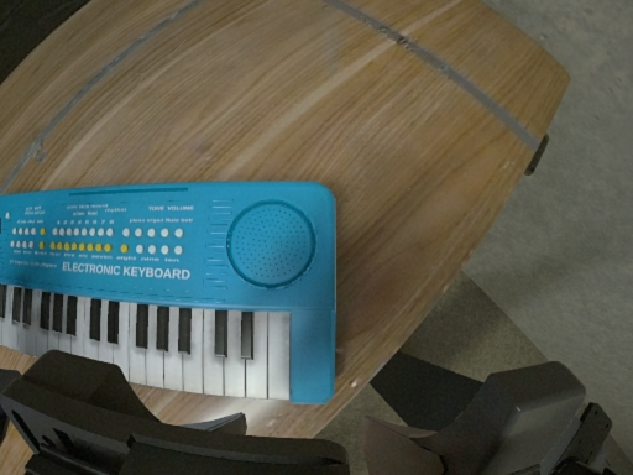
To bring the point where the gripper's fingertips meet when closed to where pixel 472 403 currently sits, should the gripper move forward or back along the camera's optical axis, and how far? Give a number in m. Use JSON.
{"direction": "back", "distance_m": 0.088}

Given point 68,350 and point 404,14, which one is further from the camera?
point 404,14

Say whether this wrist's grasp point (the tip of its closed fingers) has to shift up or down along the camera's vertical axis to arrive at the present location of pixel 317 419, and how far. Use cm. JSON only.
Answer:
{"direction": "down", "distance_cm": 6.0}

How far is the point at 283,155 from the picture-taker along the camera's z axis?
288mm

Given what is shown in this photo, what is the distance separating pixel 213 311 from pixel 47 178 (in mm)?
281

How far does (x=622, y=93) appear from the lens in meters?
0.288

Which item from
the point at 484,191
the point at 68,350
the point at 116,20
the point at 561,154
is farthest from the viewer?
the point at 561,154

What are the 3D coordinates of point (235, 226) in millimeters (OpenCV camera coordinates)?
(-59, -8, 224)

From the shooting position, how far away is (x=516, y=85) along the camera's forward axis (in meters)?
0.325

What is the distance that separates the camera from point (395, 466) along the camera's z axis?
8.5 centimetres

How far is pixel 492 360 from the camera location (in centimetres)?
106.9

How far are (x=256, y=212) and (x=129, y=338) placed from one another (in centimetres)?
14.5

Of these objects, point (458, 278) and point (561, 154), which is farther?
point (458, 278)

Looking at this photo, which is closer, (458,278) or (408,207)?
(408,207)

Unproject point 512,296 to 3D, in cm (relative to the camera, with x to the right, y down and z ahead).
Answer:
(70.9, 21.2, 98.1)

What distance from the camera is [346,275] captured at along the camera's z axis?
263mm

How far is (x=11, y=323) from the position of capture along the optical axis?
0.679ft

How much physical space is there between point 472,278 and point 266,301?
1127 millimetres

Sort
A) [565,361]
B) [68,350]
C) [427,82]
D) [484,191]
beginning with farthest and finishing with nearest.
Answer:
[565,361] > [427,82] > [484,191] > [68,350]

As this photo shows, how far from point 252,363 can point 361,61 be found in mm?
325

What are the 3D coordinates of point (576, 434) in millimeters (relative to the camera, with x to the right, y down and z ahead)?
(299, 227, 225)

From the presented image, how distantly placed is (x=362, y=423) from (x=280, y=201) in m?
0.158

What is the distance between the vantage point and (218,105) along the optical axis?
0.985 ft

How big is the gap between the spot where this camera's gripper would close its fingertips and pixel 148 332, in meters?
0.147

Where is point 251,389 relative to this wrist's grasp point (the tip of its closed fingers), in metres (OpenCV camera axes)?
(-0.041, 0.018, 0.070)

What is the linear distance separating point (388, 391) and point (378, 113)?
70.2 cm

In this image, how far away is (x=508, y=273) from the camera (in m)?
0.911
